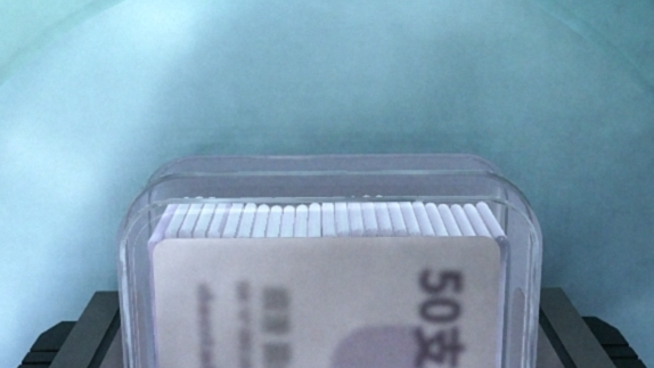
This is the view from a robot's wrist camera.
From where this photo was taken, how far away is point [39, 87]?
Roughly 16.0 cm from the viewpoint.

When you look at this picture and think about how far things are from the camera, which would you say is nearer, point [59, 196] or point [263, 300]?
Closer: point [263, 300]

Range to point [90, 11]?
Looks like 15.7 cm.

